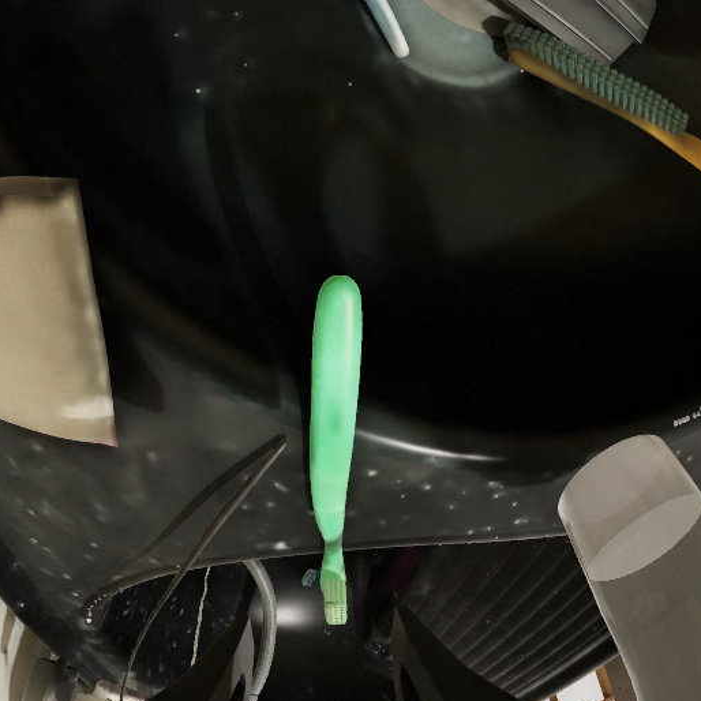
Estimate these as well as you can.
Comparing how far the grey hose at column 262, row 583 and the green brush at column 337, row 303 are from the camera, the farther is the grey hose.
Taking point column 105, row 367 as the reference, point column 533, row 262 is farther away by 140 mm.
From the look of it, point column 205, row 392 is 137 mm from the camera.
From the viewpoint of this photo, point column 55, row 521 is 175 mm away.
Measured from the camera, point column 267, row 45 is 202 mm away.
The depth of point column 124, row 603 is 331 mm.
In camera coordinates, point column 420, row 67 has a depth of 238 mm.
The direct distance between the grey hose at column 262, row 583 and point column 105, row 367 works out to 418 mm.
